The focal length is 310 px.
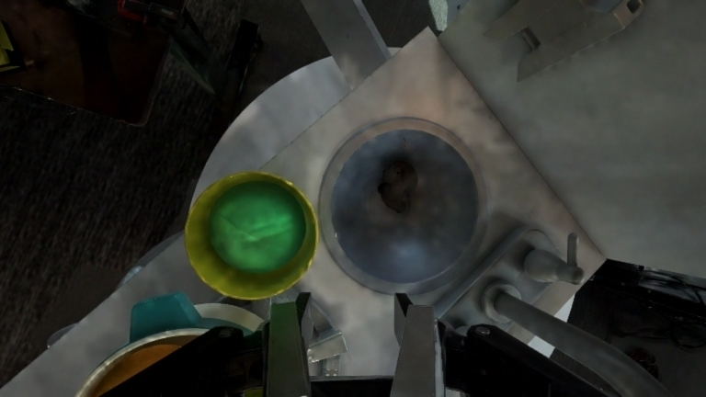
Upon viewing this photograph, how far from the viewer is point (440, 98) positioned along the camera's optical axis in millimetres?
293

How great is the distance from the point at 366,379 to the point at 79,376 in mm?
282

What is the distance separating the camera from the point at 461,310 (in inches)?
11.12

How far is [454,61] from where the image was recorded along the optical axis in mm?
294

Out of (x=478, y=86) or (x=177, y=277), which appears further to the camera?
(x=478, y=86)

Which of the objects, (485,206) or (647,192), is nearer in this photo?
(647,192)

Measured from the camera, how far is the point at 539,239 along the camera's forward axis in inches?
11.61

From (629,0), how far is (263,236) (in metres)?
0.23

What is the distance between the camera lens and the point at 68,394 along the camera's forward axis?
0.801 ft

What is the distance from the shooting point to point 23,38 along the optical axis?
51.7 centimetres

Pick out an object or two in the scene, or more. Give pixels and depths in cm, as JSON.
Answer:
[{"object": "green ball", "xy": [245, 223], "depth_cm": 18.3}]

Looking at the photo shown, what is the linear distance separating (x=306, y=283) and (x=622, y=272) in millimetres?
1896

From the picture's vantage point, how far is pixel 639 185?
0.23 metres

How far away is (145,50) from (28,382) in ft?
1.71

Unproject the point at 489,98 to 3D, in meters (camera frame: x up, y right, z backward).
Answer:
(0.094, 0.129, -0.293)

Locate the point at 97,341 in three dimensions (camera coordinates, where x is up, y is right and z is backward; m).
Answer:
(-0.113, -0.202, -0.247)

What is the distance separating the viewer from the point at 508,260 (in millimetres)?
290

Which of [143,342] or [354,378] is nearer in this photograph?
[354,378]
